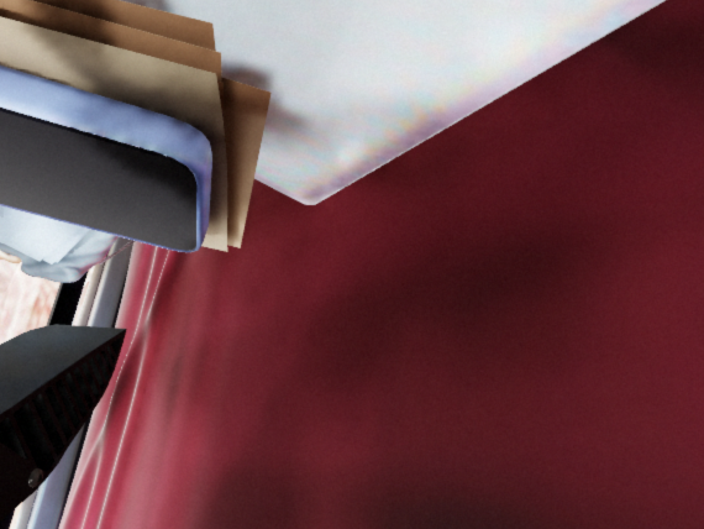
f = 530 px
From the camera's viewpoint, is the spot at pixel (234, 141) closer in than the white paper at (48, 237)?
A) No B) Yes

B

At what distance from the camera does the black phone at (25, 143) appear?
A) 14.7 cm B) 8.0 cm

A

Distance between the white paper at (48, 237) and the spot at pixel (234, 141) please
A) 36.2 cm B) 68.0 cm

B

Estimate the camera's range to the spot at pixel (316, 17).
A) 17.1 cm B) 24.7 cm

A

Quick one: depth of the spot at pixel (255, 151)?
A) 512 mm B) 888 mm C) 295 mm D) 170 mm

D

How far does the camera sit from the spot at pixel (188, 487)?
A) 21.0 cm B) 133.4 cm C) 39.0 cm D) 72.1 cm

D

